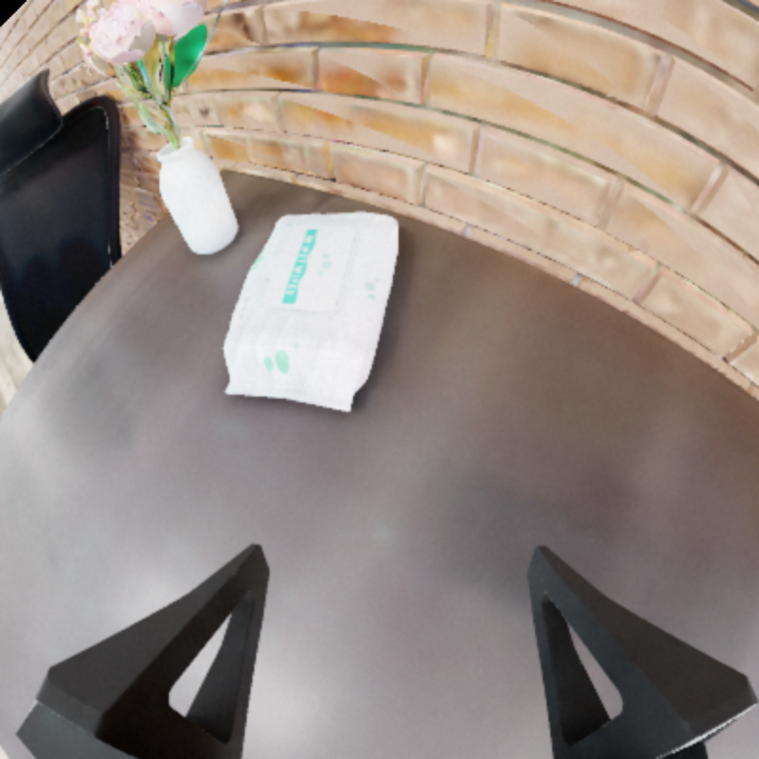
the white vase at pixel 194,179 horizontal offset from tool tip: left 196 millimeters
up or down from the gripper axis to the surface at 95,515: down
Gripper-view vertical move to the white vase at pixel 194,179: up
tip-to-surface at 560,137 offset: right 127 millimeters, then up 179 millimeters, then forward 224 millimeters
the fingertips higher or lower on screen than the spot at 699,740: higher
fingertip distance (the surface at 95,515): 301 millimeters
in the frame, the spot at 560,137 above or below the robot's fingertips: above
